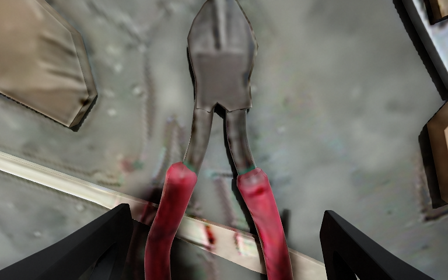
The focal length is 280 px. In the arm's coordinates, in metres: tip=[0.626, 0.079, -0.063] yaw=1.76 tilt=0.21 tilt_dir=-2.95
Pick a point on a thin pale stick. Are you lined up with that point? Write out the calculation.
Thin pale stick: pixel (137, 208)
Where the gripper would land: (228, 179)
Offset right in the image ≈ -0.048 m
Offset up in the image ≈ -0.016 m
Image right, in the arm's axes = (cos(yaw), sin(yaw)) = (cos(1.76), sin(1.76)) = (-0.188, 0.982)
Image up, in the arm's axes = (-sin(yaw), cos(yaw)) = (-0.982, -0.188)
Move = offset right × image right + offset up × image up = -0.048 × (-0.188, 0.982) + (-0.016) × (-0.982, -0.188) = (0.025, -0.044) m
Target = tip + move = (0.626, 0.079) + (0.025, -0.044) = (0.651, 0.035) m
Distance to move = √(0.025² + (-0.044)²) = 0.051 m
Lined up (within 0.02 m)? 0.051 ≥ 0.02, so no
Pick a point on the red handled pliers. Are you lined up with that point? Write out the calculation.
Red handled pliers: pixel (227, 24)
Where the gripper would land: (228, 179)
Offset right in the image ≈ -0.001 m
Offset up in the image ≈ 0.076 m
Image right, in the arm's axes = (cos(yaw), sin(yaw)) = (cos(1.76), sin(1.76)) = (-0.188, 0.982)
Image up, in the arm's axes = (-sin(yaw), cos(yaw)) = (-0.982, -0.188)
Move = offset right × image right + offset up × image up = -0.001 × (-0.188, 0.982) + 0.076 × (-0.982, -0.188) = (-0.074, -0.015) m
Target = tip + move = (0.626, 0.079) + (-0.074, -0.015) = (0.552, 0.064) m
Distance to move = √((-0.074)² + (-0.015)²) = 0.076 m
Lined up (within 0.02 m)? 0.076 ≥ 0.02, so no
